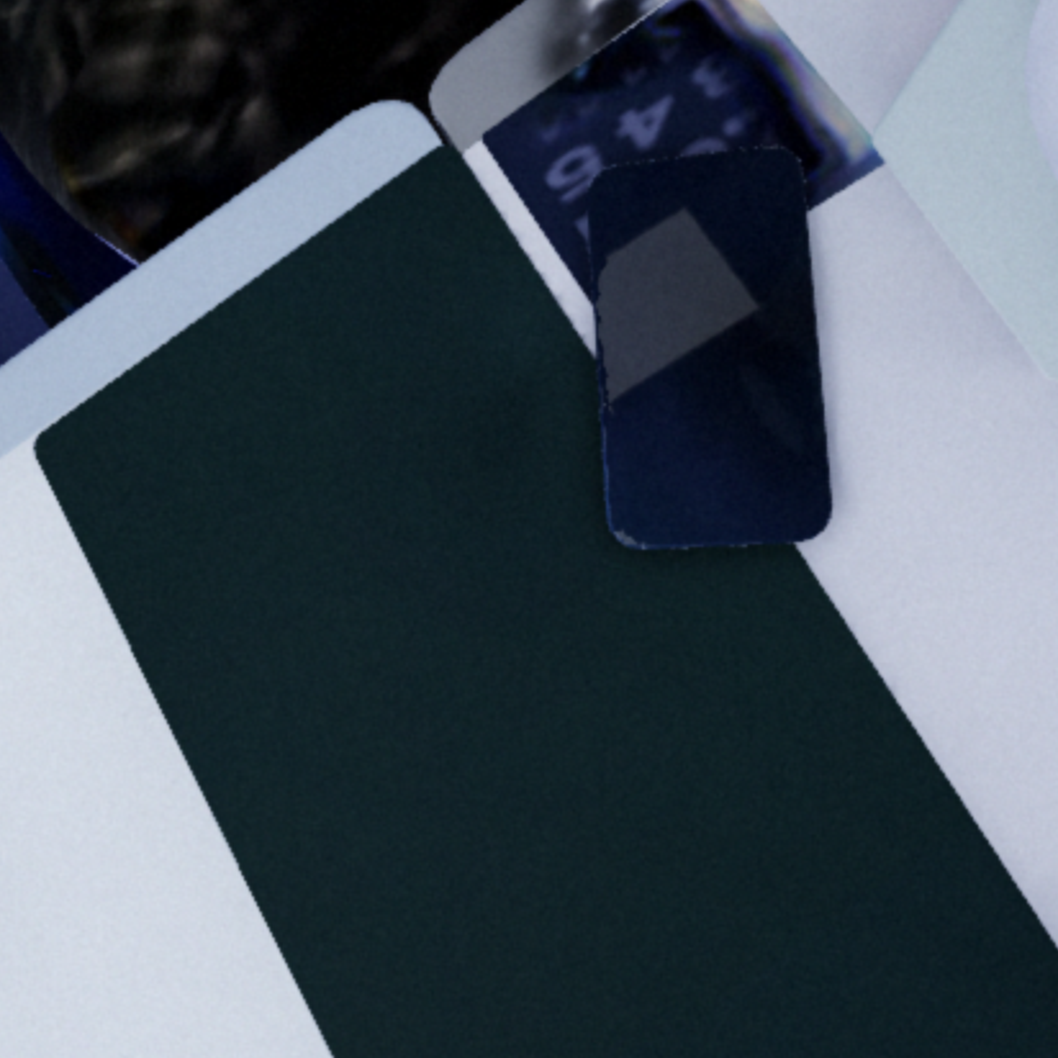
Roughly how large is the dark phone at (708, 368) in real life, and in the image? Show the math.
True span ≈ 15.5 cm
Edges: (692, 154), (722, 546)
Span in pixels = √((722 − 692)² + (546 − 154)²) = 393 px
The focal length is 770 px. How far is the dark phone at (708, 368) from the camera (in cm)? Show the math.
Depth = focal length × true span ÷ span in pixels = 770 × 15.5 ÷ 393 = 30.4 cm
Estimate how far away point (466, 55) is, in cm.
33.1
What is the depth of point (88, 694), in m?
0.349
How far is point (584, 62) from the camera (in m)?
0.321
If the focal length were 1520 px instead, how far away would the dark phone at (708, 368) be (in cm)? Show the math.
Depth = focal length × true span ÷ span in pixels = 1520 × 15.5 ÷ 393 = 59.9 cm
